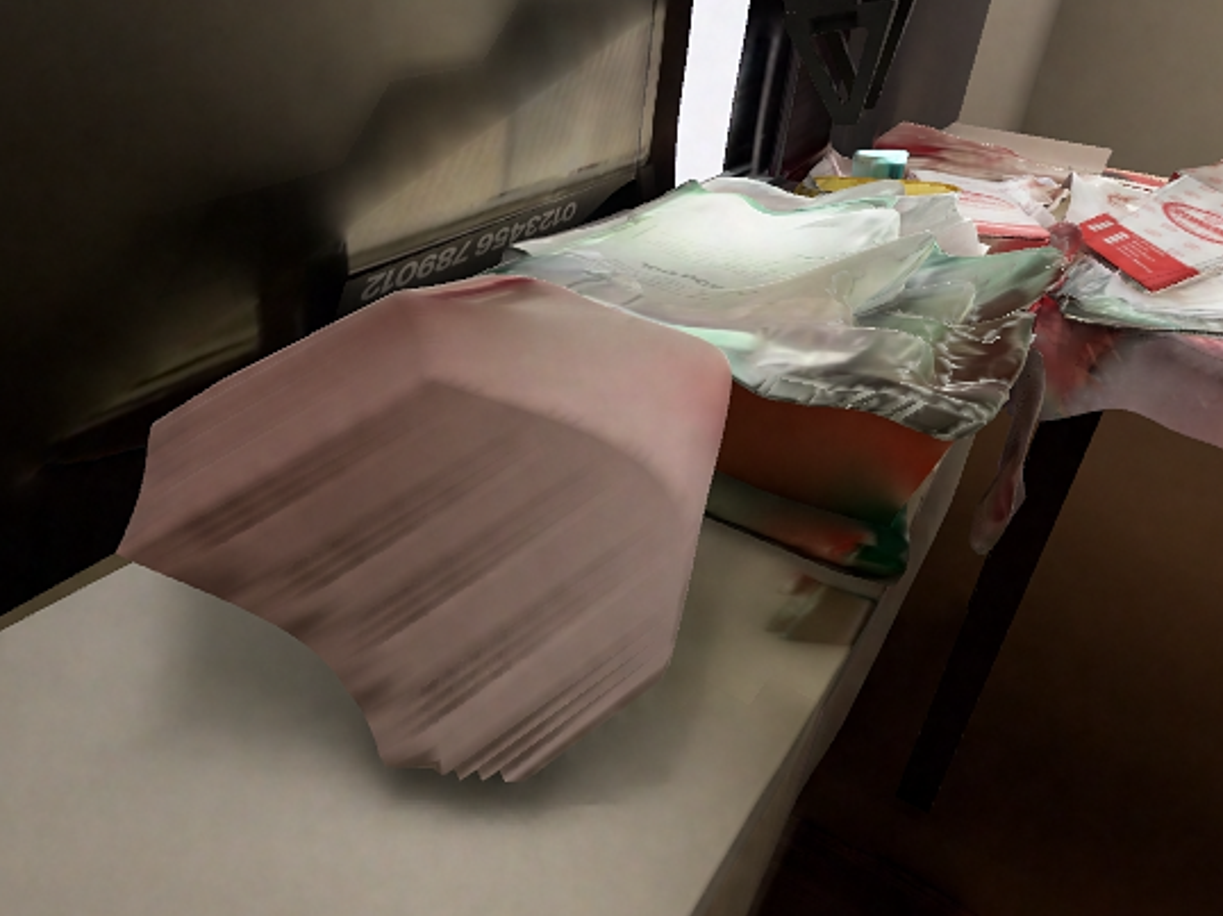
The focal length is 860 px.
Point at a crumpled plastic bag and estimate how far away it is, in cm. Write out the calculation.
Pixel: (712, 289)
Edge pixels: (568, 241), (1027, 351)
Apparent span = sqrt((1027 - 568)^2 + (351 - 241)^2) = 472 px
Real span ≈ 24.5 cm
Depth = focal length * real span / apparent span = 860 * 24.5 / 472 = 44.6 cm
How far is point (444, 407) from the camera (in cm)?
25.7
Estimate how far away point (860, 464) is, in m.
0.40
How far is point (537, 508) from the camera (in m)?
0.26
